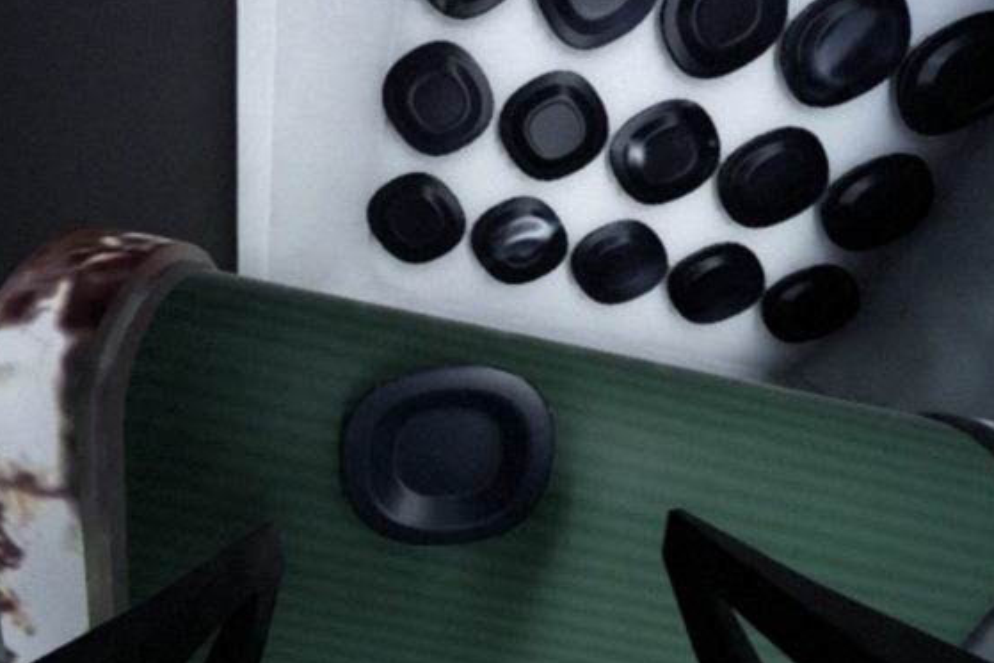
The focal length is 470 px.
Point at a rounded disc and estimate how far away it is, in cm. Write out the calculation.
Pixel: (482, 423)
Opposite edges: (343, 455), (553, 455)
Apparent size = 553 − 343 = 210 px
True size ≈ 6.1 cm
Distance from the camera = focal length × true size / apparent size = 470 × 6.1 / 210 = 13.7 cm
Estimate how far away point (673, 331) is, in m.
0.37
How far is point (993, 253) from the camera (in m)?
0.28
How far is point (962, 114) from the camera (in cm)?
27.6
